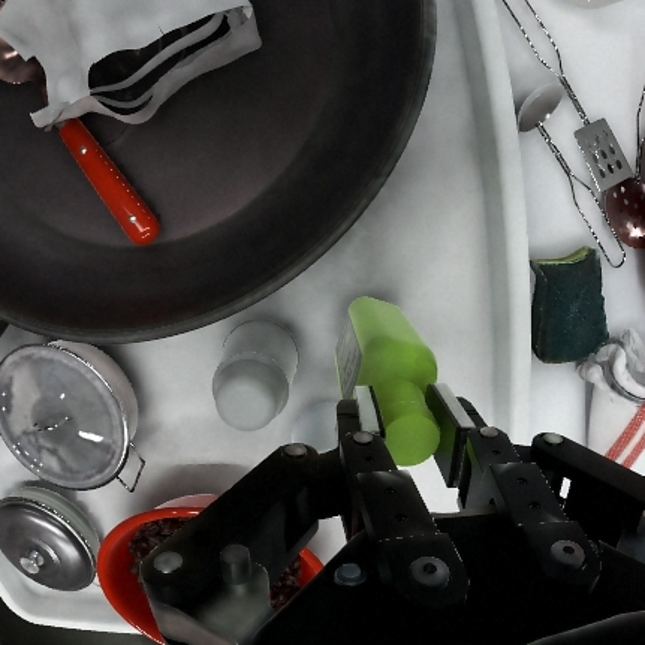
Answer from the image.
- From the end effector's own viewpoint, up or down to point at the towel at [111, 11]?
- Up
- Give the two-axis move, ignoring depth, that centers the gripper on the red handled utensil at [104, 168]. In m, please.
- Left 0.145 m, up 0.096 m
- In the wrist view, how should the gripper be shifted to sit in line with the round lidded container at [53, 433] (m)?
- Left 0.191 m, down 0.056 m
